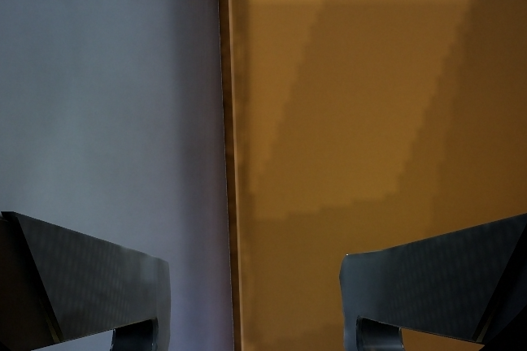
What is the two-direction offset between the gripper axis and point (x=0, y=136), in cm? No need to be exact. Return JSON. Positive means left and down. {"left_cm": 6, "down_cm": -3}
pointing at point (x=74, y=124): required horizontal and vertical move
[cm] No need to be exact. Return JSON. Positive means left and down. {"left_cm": 4, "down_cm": -3}
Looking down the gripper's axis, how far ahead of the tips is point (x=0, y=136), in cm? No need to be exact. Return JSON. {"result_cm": 3}
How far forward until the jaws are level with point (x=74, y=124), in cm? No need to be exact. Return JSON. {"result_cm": 4}
